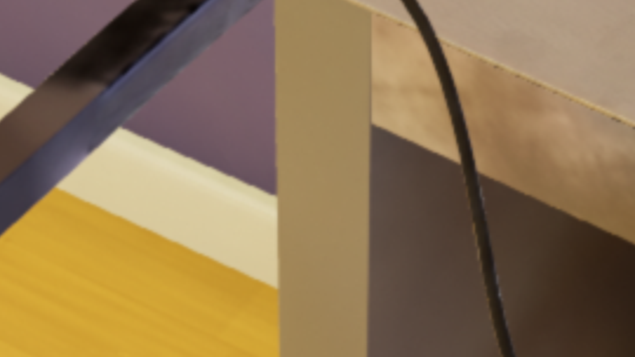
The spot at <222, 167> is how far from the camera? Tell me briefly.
Roughly 264 centimeters.
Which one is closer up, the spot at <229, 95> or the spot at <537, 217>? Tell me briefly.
Going with the spot at <537, 217>.
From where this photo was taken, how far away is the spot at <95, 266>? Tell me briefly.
That's 269 centimeters.
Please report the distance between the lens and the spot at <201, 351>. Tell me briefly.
Around 262 centimeters.
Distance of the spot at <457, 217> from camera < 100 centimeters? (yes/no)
No
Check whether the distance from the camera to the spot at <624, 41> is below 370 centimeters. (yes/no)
Yes
